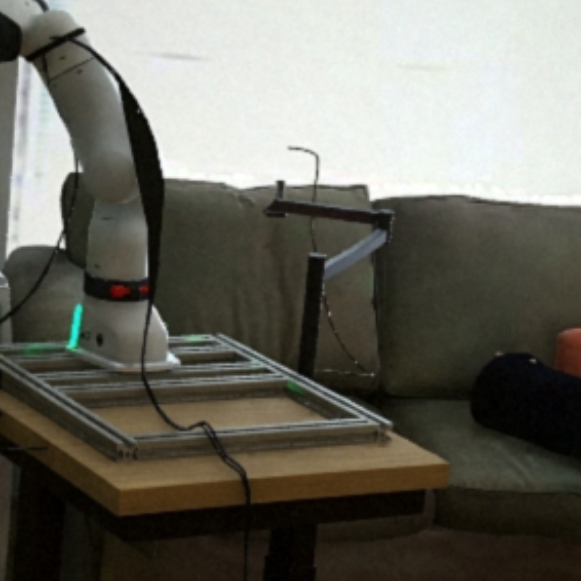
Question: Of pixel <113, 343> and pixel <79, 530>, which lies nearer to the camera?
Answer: Pretty sure it's pixel <113, 343>.

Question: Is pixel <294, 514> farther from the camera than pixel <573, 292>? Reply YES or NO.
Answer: NO

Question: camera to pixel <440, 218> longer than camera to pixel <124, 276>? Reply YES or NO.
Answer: YES

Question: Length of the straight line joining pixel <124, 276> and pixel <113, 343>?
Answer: Best guess: 0.13m.

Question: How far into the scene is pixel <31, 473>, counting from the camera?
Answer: Pixel <31, 473> sits about 3.85m away.

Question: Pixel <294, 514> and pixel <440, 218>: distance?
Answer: It's about 1.91m.

